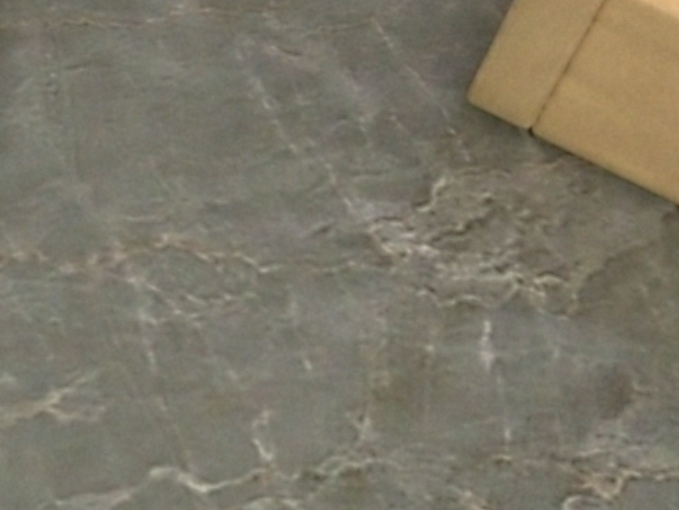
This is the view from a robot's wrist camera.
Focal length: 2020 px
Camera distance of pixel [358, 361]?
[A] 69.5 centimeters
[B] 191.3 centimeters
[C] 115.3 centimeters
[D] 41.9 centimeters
D
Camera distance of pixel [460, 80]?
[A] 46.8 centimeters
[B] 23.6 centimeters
A
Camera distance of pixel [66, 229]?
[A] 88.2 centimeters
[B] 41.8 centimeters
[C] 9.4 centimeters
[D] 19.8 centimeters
B
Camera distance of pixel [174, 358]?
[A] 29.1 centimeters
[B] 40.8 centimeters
B
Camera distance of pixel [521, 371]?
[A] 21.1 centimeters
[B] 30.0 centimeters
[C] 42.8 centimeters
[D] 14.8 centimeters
C
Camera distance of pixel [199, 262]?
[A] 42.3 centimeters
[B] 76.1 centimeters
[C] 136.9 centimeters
A
